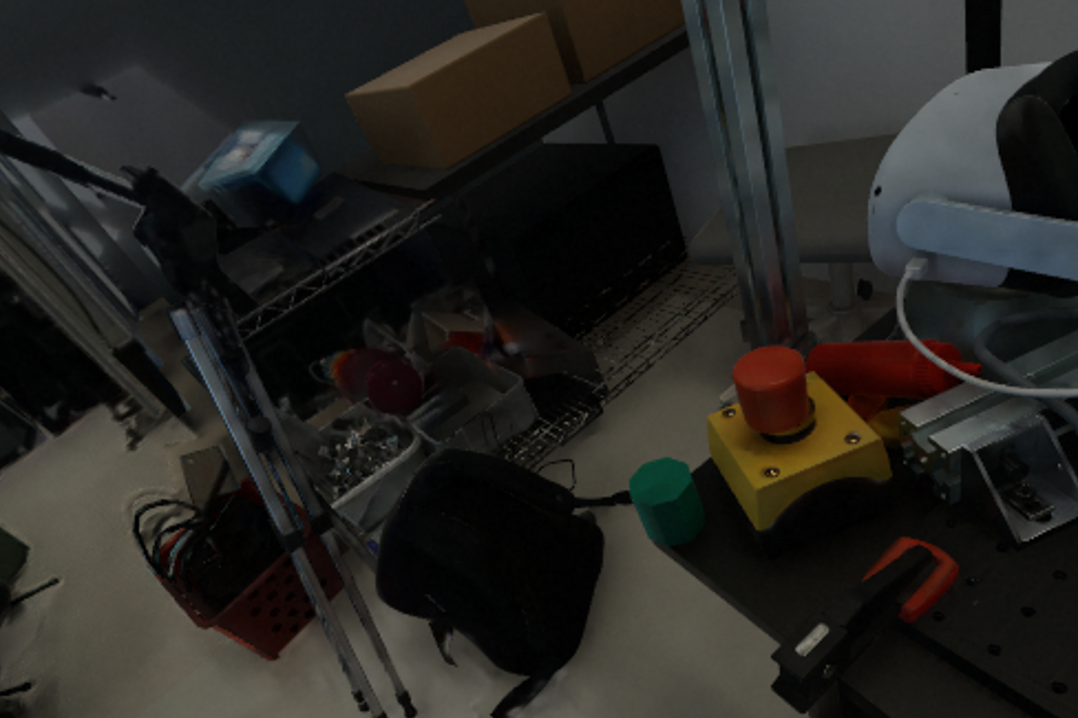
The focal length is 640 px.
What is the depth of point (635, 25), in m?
1.344
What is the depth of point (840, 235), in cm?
109.9
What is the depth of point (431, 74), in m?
1.127
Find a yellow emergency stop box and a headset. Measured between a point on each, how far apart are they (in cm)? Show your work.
Yellow emergency stop box: at (827, 456), depth ≈ 33.5 cm
Headset: at (946, 195), depth ≈ 35.1 cm
Difference across the image ≈ 15.9 cm
Depth difference = 35.1 - 33.5 = 1.6 cm
Total distance = sqrt(difference across the image^2 + depth difference^2) = sqrt(15.9^2 + 1.6^2) = 16.0 cm
